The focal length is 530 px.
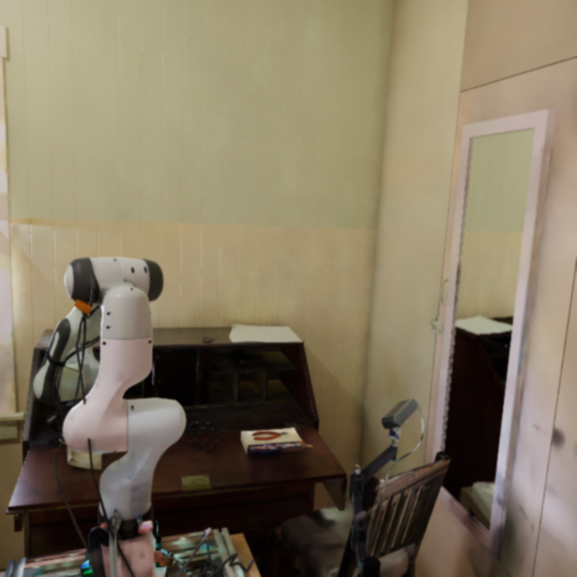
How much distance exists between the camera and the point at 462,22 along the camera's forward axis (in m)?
1.84

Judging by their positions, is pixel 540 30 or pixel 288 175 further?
pixel 288 175

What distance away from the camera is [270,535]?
6.283 ft

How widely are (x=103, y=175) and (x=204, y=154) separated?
0.41 metres

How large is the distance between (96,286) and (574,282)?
1.19 meters

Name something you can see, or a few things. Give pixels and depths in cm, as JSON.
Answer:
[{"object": "thick book", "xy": [259, 446], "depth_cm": 170.3}, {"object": "paper sheet", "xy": [271, 334], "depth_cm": 223.2}]

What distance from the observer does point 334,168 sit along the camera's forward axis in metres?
2.37

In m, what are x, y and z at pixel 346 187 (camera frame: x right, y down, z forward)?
(0.264, -0.461, 2.403)

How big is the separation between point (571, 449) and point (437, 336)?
0.68m

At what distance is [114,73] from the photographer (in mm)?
2055

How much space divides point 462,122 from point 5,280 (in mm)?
1806

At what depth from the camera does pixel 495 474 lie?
1.67 m

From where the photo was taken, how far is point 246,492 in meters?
1.94

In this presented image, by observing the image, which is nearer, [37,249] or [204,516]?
[204,516]

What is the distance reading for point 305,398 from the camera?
2.07 meters

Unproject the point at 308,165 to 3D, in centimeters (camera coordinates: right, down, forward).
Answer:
(9.0, -54.3, 233.6)

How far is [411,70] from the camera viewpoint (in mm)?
2181

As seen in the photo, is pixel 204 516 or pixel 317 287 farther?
pixel 317 287
